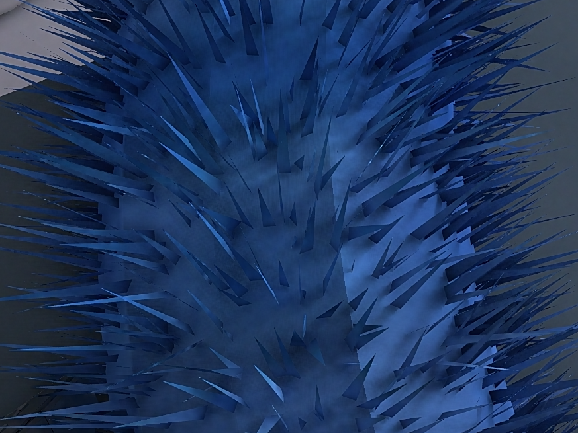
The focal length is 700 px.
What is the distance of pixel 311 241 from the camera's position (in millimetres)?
86

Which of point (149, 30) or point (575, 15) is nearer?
point (149, 30)

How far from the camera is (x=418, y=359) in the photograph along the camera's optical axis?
0.298ft

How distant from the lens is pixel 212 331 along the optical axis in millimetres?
89

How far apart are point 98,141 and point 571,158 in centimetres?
11.5

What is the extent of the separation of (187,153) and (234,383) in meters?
0.029

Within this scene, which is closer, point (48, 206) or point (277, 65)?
point (277, 65)

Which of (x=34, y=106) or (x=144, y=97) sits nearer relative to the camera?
(x=144, y=97)

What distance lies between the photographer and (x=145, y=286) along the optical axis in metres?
0.095

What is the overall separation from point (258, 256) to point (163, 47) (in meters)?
0.033

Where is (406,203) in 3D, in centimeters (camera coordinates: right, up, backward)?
(1.6, 0.2, -9.6)

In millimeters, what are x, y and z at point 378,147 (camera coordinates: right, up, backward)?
(12, 9, -96)

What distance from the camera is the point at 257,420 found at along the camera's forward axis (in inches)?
3.39

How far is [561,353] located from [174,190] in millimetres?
113

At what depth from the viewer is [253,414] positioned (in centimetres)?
8.6

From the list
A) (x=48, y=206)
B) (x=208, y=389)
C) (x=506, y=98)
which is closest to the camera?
(x=208, y=389)

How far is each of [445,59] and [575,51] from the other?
9.0cm

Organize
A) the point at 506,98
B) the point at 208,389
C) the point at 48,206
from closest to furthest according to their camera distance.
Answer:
the point at 208,389 → the point at 48,206 → the point at 506,98

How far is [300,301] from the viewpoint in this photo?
0.279 ft

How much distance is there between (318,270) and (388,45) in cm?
3.5

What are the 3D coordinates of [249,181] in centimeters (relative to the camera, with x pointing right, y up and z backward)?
(-0.5, 0.5, -9.1)

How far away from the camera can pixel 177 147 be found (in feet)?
0.284

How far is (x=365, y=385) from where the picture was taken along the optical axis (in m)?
0.086
